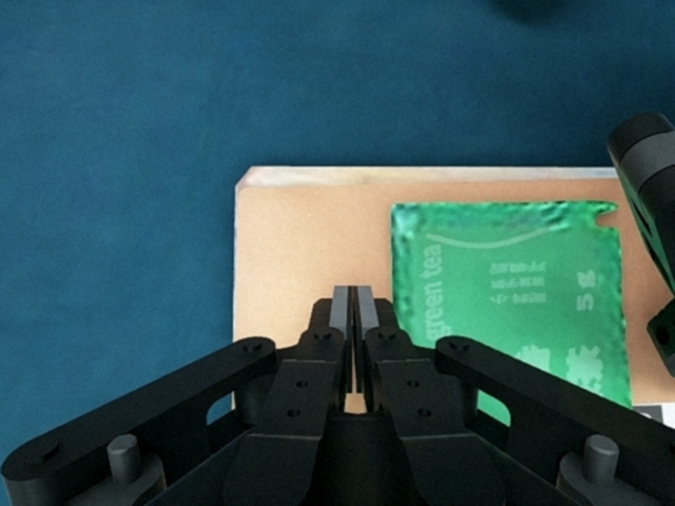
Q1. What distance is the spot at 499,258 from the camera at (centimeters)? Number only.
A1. 16.6

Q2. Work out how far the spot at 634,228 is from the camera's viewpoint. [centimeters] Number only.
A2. 17.2

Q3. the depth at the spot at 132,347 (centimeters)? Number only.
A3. 17.5

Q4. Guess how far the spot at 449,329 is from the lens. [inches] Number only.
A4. 6.4

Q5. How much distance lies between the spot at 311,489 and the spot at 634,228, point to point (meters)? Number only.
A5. 0.172

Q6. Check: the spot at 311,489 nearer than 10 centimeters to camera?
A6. yes

